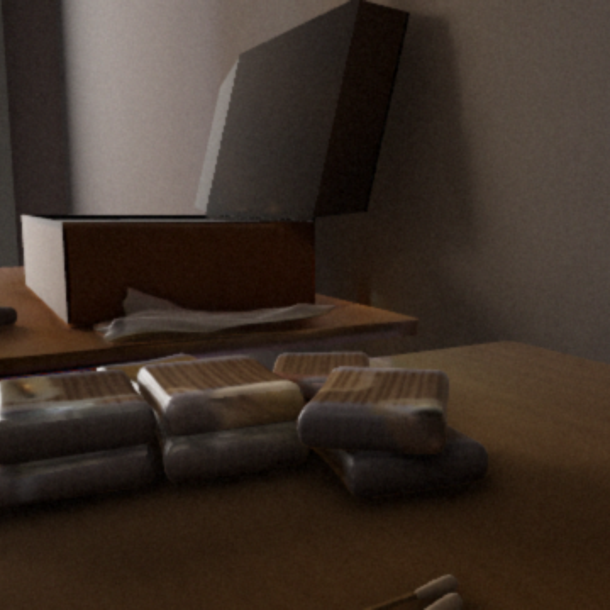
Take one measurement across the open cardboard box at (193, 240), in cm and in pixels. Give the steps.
True size ≈ 34.6 cm
Endpoints: (83, 323), (392, 93)
Size in pixels = √((392 − 83)² + (323 − 93)²) = 385 px
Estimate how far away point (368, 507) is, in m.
0.25
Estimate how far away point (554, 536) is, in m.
0.23
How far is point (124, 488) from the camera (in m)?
0.25
